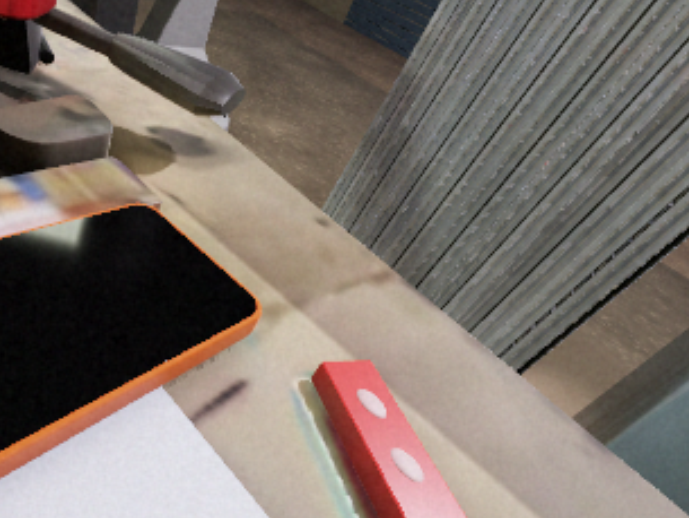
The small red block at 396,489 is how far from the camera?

15.5 cm

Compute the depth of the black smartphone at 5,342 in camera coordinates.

11.8 cm

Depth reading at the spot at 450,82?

96.4 cm

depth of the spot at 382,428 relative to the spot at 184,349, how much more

2.3 cm

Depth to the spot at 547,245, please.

92.2 cm

